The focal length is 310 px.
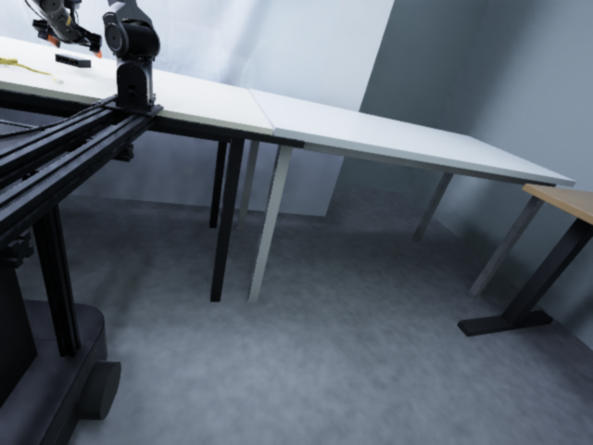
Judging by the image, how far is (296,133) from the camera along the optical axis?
927mm

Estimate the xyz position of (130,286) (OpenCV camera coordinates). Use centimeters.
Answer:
(-67.2, 25.7, 123.6)

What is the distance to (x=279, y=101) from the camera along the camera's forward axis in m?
1.332

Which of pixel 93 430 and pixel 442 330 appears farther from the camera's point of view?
pixel 442 330

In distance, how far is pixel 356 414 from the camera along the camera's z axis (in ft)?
3.266

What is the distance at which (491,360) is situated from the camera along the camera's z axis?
1.349m

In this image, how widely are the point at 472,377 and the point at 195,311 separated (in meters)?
1.146

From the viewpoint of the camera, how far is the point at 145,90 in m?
0.677

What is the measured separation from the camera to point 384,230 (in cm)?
222.3

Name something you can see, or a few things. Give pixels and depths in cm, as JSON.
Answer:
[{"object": "black network box", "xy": [80, 62], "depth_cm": 99.4}]

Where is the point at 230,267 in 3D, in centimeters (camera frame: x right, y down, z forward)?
(-32.0, 21.7, 147.6)

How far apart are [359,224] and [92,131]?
71.83 inches

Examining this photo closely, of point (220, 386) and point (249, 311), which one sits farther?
point (249, 311)

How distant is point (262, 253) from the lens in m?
1.186

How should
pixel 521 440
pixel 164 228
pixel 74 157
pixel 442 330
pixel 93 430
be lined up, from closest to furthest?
pixel 74 157 < pixel 93 430 < pixel 521 440 < pixel 442 330 < pixel 164 228

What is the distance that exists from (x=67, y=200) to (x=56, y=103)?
1121mm

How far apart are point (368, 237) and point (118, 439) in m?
1.652

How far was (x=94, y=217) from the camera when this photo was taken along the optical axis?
1565 millimetres
